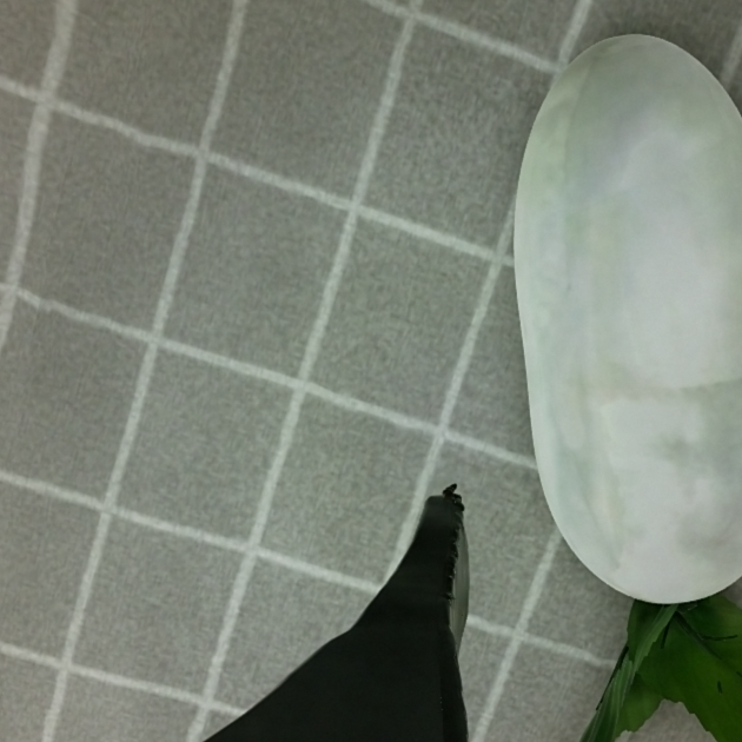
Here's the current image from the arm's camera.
[INFO] three-part TCP move to the surface at (x=561, y=153): Left 1.9 cm, up 5.8 cm and forward 5.3 cm
[INFO] the white radish @ (x=668, y=305) forward offset from fingertips along the tool axis: 3.5 cm
